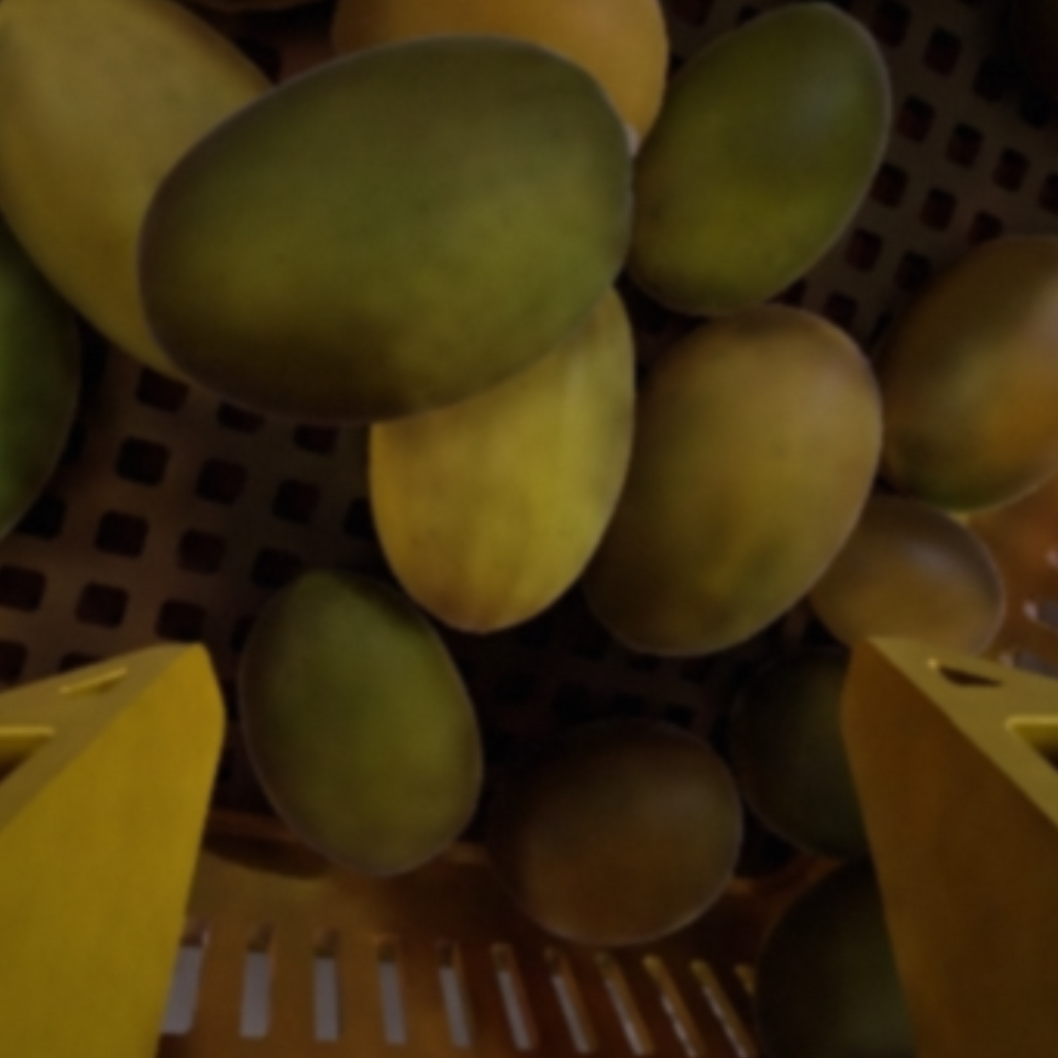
In reality, the dark green mango near (332, 233) is 0.052 meters wide.
Physically, the dark green mango near (332, 233) is about 0.078 meters in length.
In this image, the depth of the dark green mango near (332, 233) is roughly 0.104 meters.
